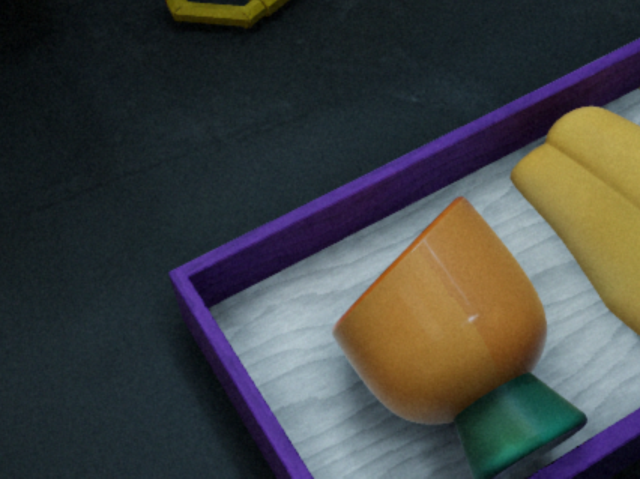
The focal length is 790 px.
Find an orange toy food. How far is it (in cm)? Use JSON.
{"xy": [460, 305], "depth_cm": 12.7}
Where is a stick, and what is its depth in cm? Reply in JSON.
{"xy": [188, 14], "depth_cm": 24.3}
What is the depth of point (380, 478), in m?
0.144
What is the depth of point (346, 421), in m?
0.152
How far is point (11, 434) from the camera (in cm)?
16.5
